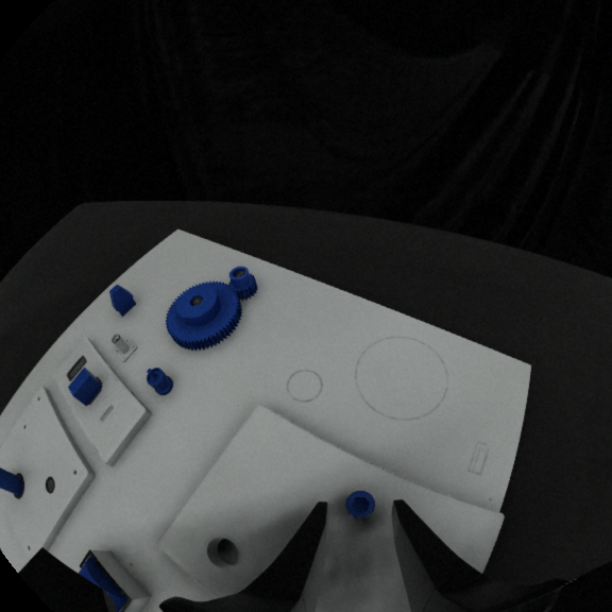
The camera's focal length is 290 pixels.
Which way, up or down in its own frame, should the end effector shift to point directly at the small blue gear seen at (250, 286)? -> up
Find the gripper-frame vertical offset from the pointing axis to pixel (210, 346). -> 45 mm up
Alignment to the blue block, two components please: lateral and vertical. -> 188 mm to the left / 28 mm up
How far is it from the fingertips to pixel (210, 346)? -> about 148 mm
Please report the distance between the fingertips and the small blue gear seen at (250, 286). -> about 175 mm
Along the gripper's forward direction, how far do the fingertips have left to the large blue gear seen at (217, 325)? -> about 101 mm
